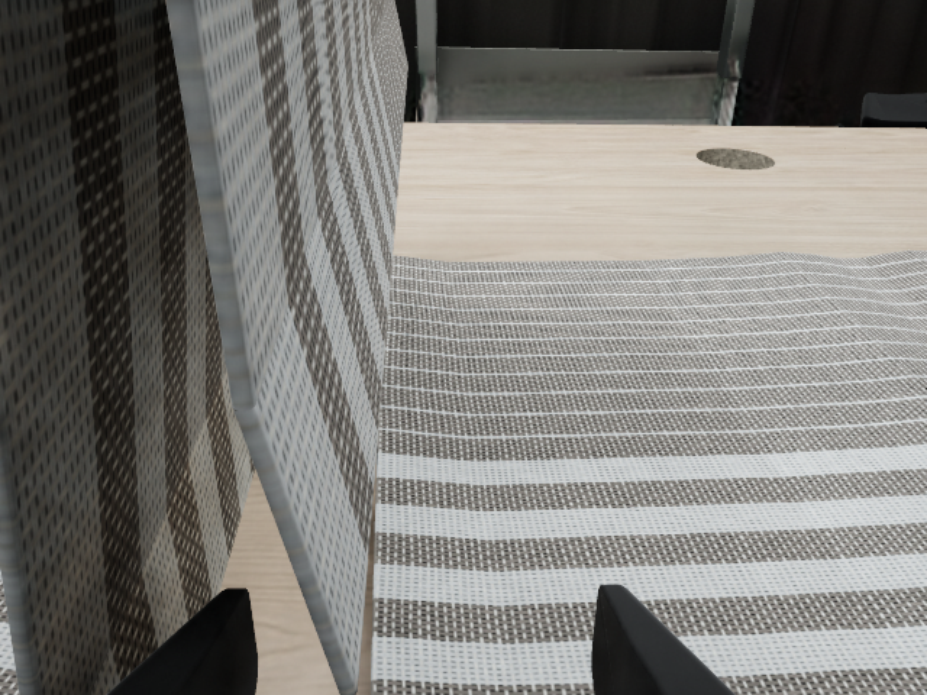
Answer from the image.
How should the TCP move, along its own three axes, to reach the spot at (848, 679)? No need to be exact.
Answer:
9 cm right / 7 cm down / 5 cm forward
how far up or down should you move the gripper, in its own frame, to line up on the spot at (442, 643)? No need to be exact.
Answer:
6 cm down
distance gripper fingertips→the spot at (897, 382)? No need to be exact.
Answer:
roughly 24 cm
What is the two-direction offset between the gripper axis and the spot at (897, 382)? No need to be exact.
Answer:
16 cm right / 6 cm down
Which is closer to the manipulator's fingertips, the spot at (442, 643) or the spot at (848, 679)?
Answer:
the spot at (442, 643)
